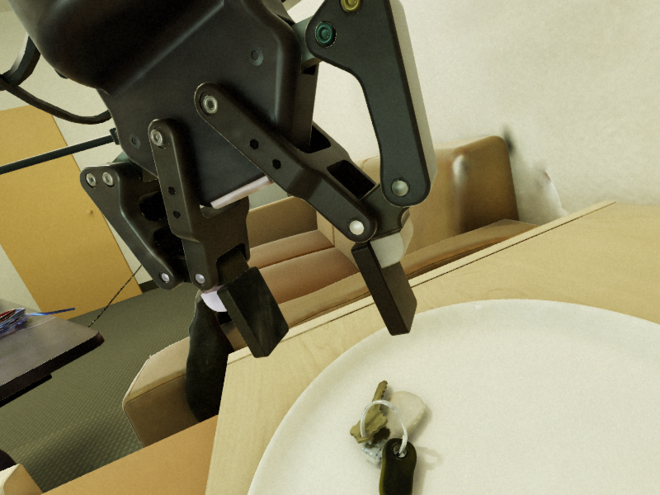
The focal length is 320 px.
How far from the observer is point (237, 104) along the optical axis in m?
0.096

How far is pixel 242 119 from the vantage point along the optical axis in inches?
3.78

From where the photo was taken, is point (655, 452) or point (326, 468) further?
point (326, 468)

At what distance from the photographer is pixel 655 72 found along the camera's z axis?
1.102 ft

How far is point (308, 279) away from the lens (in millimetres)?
1323

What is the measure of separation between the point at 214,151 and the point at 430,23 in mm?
810

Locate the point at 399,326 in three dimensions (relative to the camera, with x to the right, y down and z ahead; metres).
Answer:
(0.026, 0.028, 0.112)

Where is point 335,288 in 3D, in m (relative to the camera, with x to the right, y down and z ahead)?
(0.014, 0.065, 0.526)

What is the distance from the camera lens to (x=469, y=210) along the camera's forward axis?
0.587m

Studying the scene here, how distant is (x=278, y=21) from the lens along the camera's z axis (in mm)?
89

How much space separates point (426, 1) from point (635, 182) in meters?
0.590

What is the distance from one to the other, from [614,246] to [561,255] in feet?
0.170

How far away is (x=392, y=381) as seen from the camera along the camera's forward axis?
235 mm

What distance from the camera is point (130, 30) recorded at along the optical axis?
9.3 cm

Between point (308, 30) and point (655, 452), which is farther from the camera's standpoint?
point (655, 452)

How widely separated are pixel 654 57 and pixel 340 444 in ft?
1.748

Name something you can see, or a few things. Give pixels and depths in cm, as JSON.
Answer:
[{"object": "keys", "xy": [393, 417], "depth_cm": 19.7}]

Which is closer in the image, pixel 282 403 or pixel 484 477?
pixel 484 477
